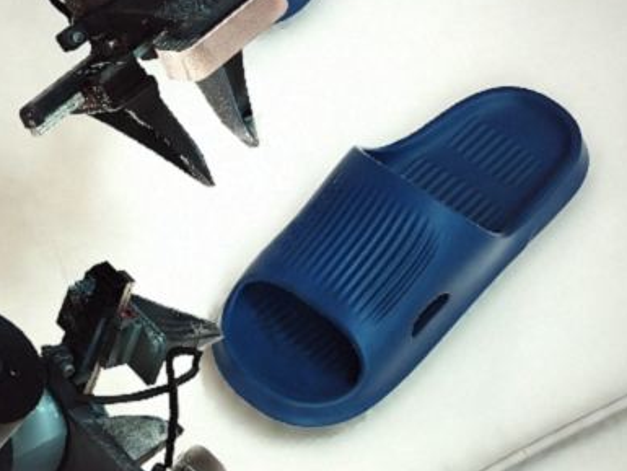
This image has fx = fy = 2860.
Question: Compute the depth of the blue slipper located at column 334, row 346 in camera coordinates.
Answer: Roughly 1.59 meters.

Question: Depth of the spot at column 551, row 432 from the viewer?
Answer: Roughly 1.55 meters.

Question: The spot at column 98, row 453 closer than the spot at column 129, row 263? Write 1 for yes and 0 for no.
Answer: 1

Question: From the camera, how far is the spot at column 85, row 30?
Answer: Roughly 1.51 meters.

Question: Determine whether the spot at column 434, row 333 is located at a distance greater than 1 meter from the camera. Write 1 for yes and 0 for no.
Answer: 1

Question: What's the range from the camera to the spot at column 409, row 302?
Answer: Roughly 1.56 meters.

